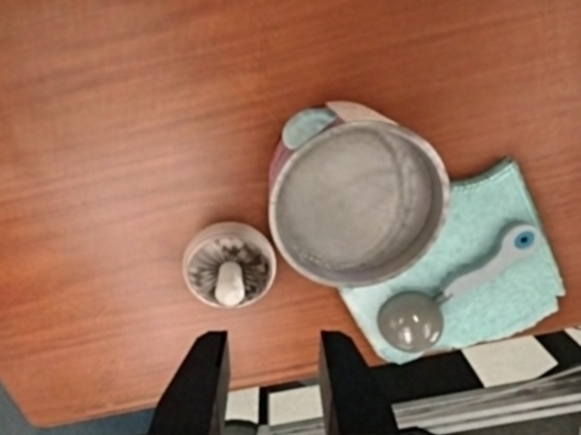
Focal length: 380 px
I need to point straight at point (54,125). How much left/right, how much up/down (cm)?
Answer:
left: 10.3 centimetres, then up: 7.5 centimetres
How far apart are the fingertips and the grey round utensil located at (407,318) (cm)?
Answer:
roughly 8.2 centimetres
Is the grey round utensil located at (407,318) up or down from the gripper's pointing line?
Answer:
down
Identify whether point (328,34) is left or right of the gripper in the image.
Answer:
right
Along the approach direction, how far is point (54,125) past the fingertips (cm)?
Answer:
roughly 6.6 centimetres
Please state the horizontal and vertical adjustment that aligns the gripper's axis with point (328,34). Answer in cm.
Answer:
right: 2.3 centimetres, then up: 11.3 centimetres
